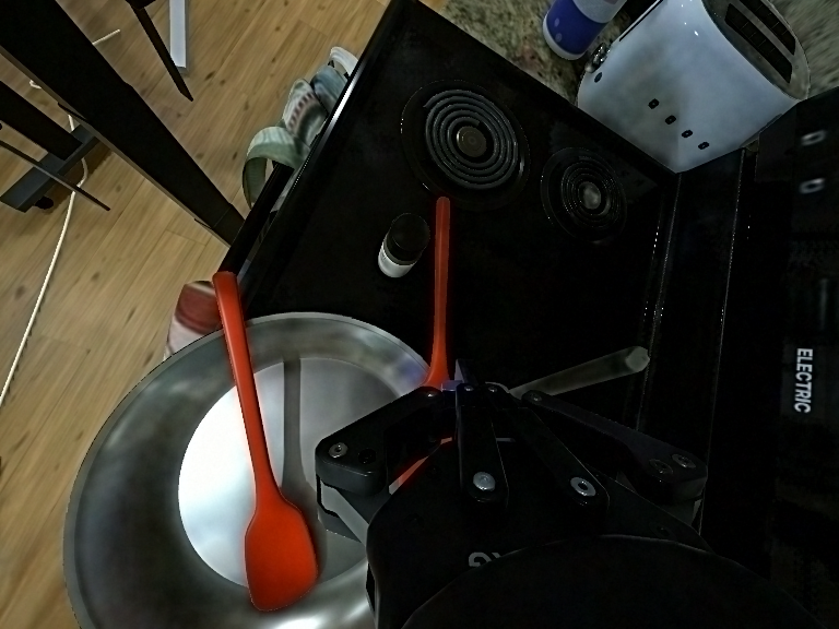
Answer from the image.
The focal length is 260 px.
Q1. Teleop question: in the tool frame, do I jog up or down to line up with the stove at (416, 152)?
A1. up

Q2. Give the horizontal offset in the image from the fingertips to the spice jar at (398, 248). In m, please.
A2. 0.049m to the left

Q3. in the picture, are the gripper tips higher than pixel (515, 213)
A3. no

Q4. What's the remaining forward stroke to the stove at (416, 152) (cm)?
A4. 24.5cm

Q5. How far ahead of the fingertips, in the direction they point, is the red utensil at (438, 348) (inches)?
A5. 3.8in

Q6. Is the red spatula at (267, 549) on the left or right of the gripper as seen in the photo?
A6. left

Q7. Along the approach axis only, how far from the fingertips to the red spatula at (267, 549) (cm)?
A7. 2.3cm

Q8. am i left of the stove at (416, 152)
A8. no

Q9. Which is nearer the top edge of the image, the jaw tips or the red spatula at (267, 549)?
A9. the jaw tips

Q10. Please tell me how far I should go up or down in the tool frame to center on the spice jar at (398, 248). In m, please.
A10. 0.080m up

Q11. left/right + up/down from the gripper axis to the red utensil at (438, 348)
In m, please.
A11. 0.009m to the left / 0.020m down

